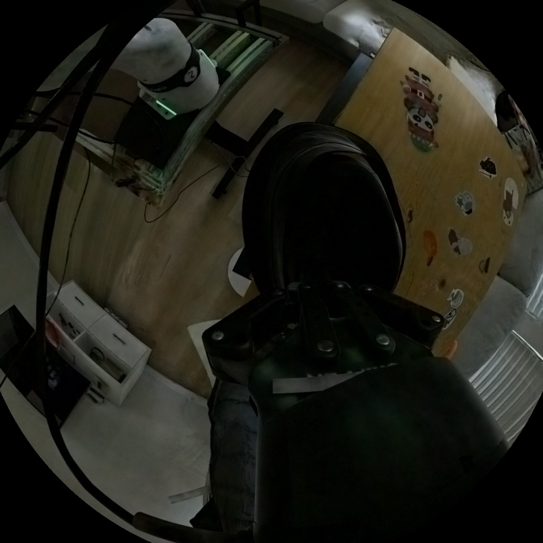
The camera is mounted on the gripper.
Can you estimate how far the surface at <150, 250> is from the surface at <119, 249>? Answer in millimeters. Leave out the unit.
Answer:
321
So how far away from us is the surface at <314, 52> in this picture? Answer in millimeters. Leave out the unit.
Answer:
747
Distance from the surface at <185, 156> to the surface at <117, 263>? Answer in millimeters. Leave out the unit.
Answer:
1385
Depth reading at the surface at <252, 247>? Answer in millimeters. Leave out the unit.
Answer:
255
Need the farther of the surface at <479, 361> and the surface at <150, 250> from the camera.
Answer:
surface at <150, 250>
